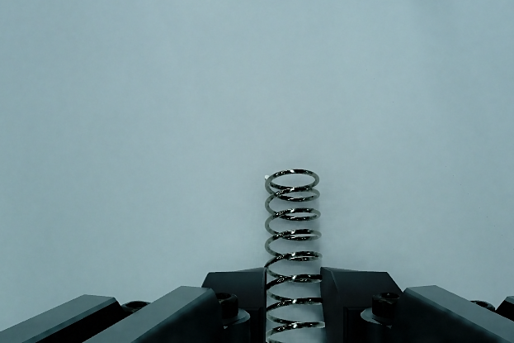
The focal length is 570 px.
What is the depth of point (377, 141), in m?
0.18
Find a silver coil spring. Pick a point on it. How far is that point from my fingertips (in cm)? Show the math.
Where the fingertips would meet: pixel (293, 277), depth ≈ 15.9 cm
Silver coil spring: pixel (268, 340), depth ≈ 14.7 cm
Forward = object depth − fingertip depth = 14.7 − 15.9 = -1.2 cm
Right of the fingertips ≈ -0.7 cm
Down from the fingertips ≈ 1.4 cm
Distance = √(forward² + right² + down²) = √((-1.2)² + (-0.7)² + 1.4²) = 2.0 cm
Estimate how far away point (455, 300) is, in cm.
7.5
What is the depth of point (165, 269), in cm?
16.3
